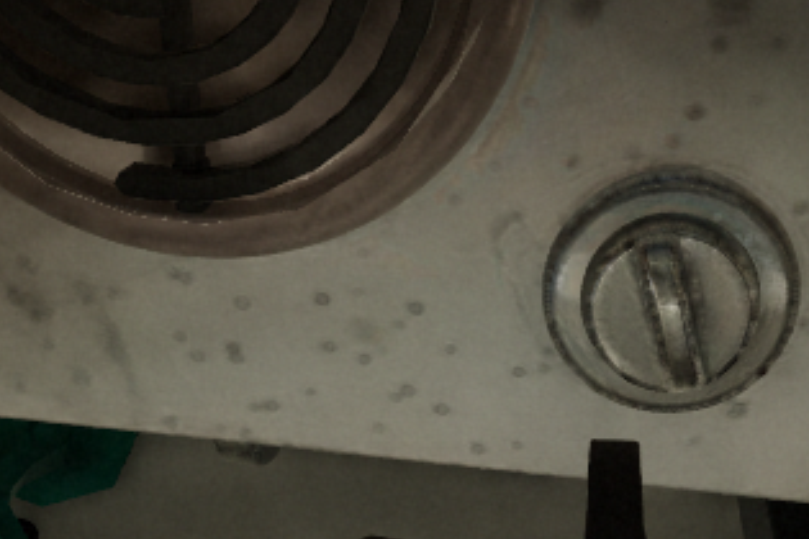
**Give the depth of the stove knob at (694, 309) relative to the camera. I need it in meters.**
Around 0.263 m.

**How much jaw opening does the stove knob at (694, 309) require, in meters?**
0.036 m, roughly.

